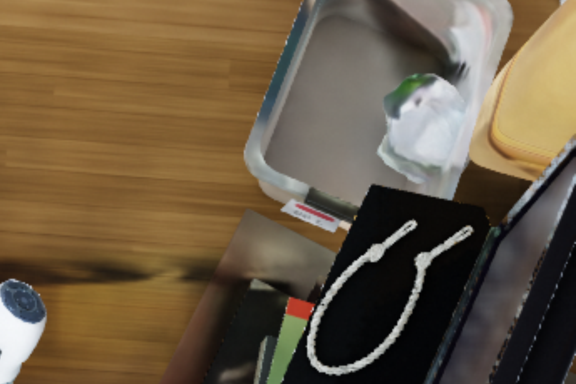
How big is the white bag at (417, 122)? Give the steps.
True span ≈ 17.0 cm
Endpoints: (395, 168), (440, 77)
Apparent span = √((440 − 395)² + (168 − 77)²) = 102 px
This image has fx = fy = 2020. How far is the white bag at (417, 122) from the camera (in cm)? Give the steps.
Depth = focal length × true span ÷ apparent span = 2020 × 17.0 ÷ 102 = 336.7 cm
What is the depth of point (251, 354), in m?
3.318
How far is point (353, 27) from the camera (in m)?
3.583
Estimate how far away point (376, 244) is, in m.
2.900
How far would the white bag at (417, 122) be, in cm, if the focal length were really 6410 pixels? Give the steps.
Depth = focal length × true span ÷ apparent span = 6410 × 17.0 ÷ 102 = 1068.3 cm
